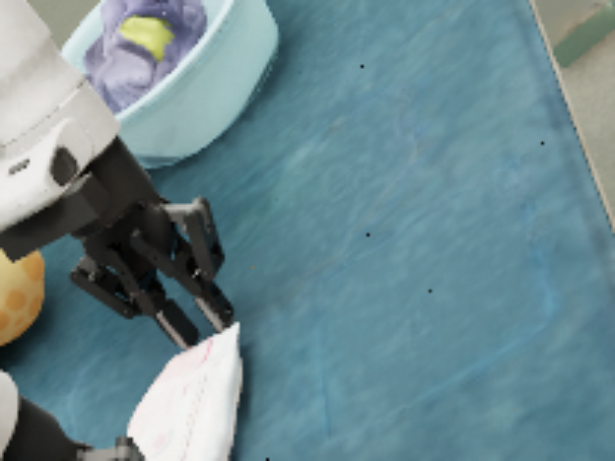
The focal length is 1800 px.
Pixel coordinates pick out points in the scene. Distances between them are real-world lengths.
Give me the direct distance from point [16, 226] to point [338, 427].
Around 27 centimeters.

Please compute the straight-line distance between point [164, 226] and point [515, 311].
Around 28 centimeters.

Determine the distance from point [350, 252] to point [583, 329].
Around 27 centimeters.

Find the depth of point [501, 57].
Around 141 centimeters.

